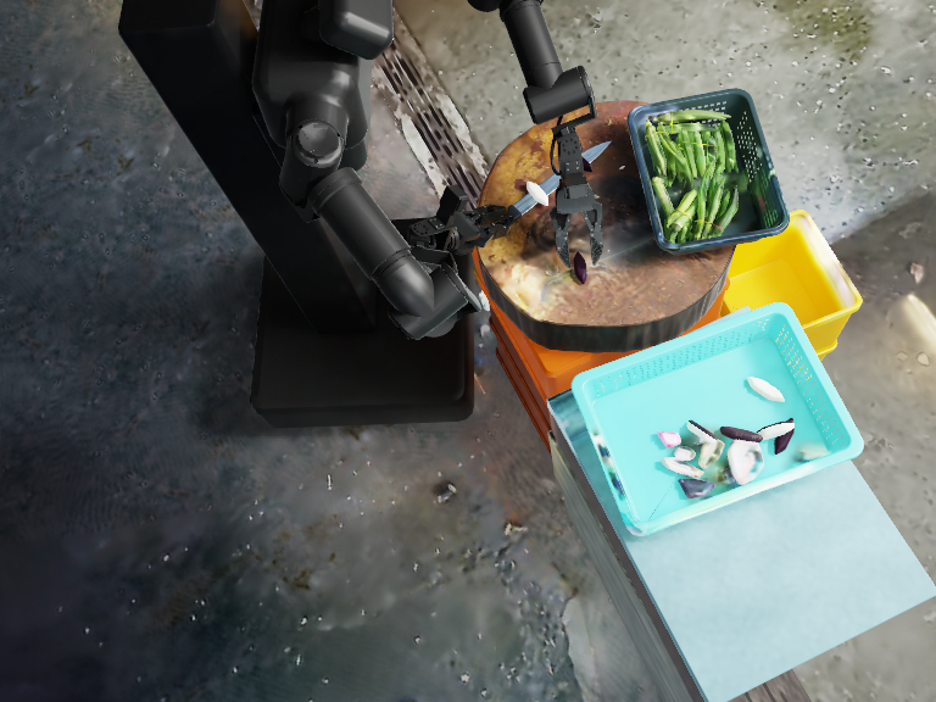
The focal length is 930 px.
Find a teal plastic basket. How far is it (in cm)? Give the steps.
Location: (633, 469)
Endpoints: (599, 459), (827, 374)
Apparent size = √((827 − 599)² + (459 − 374)²) = 243 px
Physical size ≈ 42.6 cm
Distance from the camera = focal length × physical size ÷ apparent size = 930 × 42.6 ÷ 243 = 163.0 cm
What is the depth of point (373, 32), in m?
1.47
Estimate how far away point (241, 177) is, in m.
1.84
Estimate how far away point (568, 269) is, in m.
1.94
